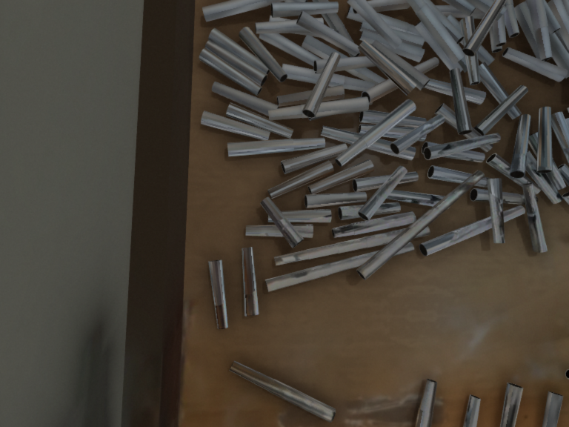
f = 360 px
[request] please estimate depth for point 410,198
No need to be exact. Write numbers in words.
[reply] Twenty-three centimetres
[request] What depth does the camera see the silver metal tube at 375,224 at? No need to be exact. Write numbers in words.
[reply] Twenty-two centimetres
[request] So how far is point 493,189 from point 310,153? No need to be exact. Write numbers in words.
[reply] Eleven centimetres
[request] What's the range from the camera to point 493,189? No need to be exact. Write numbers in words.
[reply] Twenty-two centimetres
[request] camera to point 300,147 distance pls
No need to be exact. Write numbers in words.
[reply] Twenty-two centimetres
